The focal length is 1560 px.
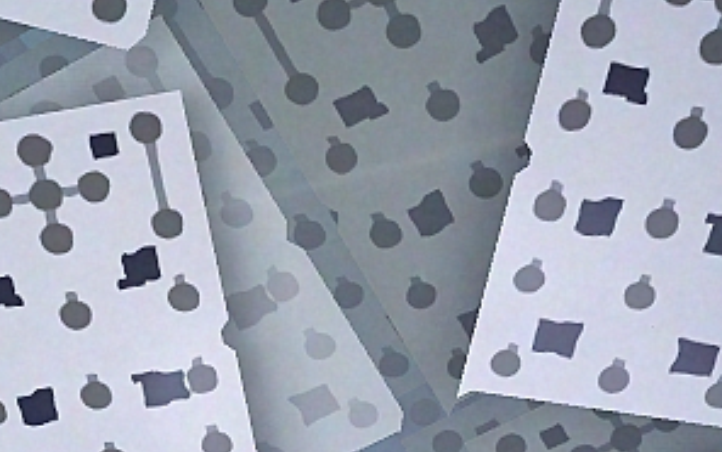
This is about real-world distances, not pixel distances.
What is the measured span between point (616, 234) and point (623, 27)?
0.03m

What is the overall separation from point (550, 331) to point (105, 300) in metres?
0.07

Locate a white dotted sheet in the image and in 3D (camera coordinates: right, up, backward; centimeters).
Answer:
[672, 176], at (4.3, 0.7, -22.3)

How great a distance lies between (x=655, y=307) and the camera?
9.10 inches

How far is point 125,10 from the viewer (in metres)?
0.21

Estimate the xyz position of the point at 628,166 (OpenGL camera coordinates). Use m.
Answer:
(0.037, 0.008, -0.222)

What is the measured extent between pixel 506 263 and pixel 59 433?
7.2cm

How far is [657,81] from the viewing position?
0.22 m

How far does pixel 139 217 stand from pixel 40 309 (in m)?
0.02

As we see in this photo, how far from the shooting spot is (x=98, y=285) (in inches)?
8.78

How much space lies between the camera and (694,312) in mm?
232

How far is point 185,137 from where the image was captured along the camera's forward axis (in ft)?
0.70

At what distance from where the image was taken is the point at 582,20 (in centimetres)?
21.2

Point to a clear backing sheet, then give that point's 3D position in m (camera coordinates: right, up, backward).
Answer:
(312, 122), at (-0.007, 0.014, -0.215)

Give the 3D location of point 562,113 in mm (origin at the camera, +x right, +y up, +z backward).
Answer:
(27, 16, -217)

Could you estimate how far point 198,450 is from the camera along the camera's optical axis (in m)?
0.24
